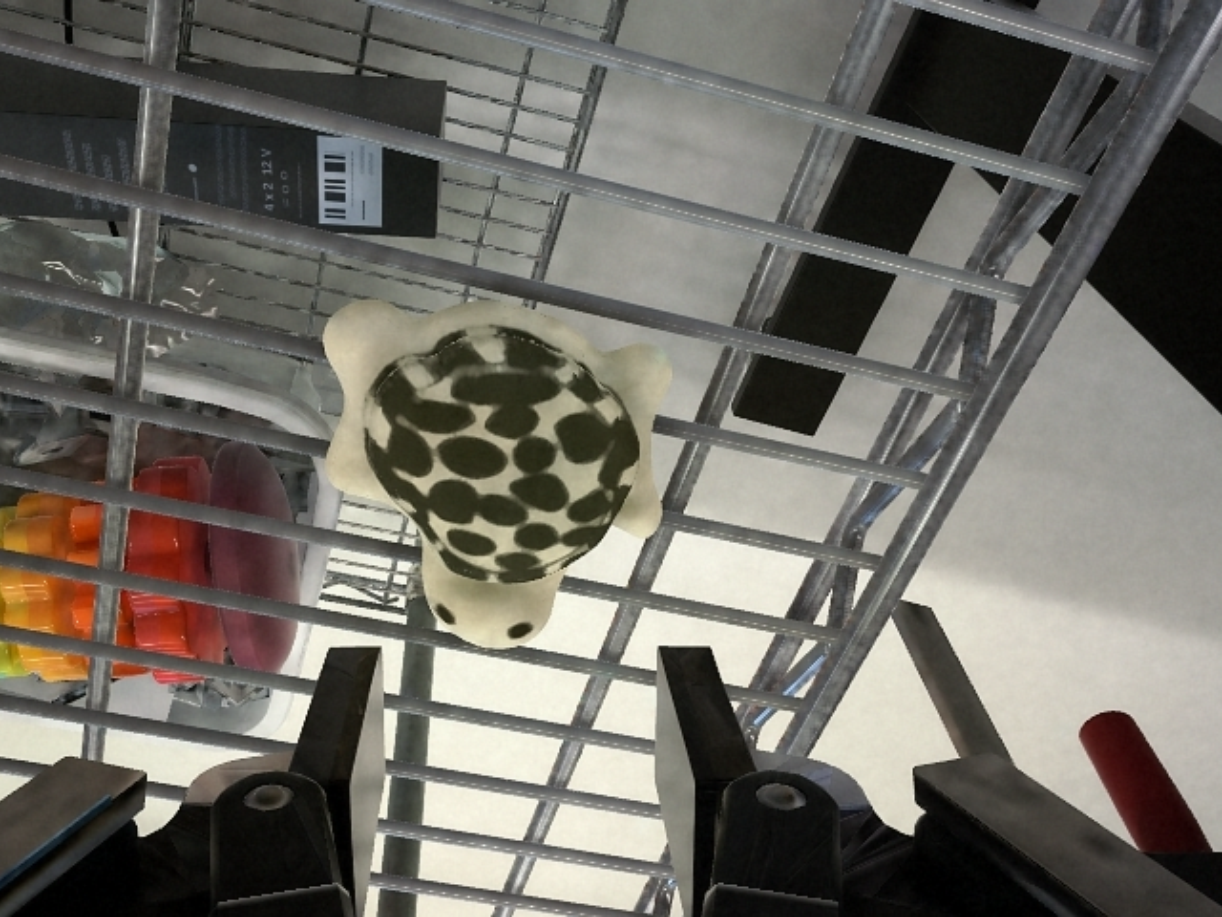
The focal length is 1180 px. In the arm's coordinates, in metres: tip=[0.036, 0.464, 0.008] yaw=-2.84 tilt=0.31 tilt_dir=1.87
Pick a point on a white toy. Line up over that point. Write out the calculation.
White toy: at (466, 442)
Where the gripper would land: (517, 573)
Error right in the image ≈ -0.008 m
Error up in the image ≈ 0.025 m
Image right, in the arm's axes = (cos(yaw), sin(yaw)) = (cos(-2.84), sin(-2.84)) = (-0.955, -0.297)
Image up, in the arm's axes = (-sin(yaw), cos(yaw)) = (0.297, -0.955)
Move = error right × image right + error up × image up = -0.008 × (-0.955, -0.297) + 0.025 × (0.297, -0.955) = (0.015, -0.021) m
Goal = tip + move = (0.036, 0.464) + (0.015, -0.021) = (0.051, 0.443) m
Length of the move = √(0.015² + (-0.021)²) = 0.026 m
Lined up already (within 0.02 m)? 0.026 ≥ 0.02, so no
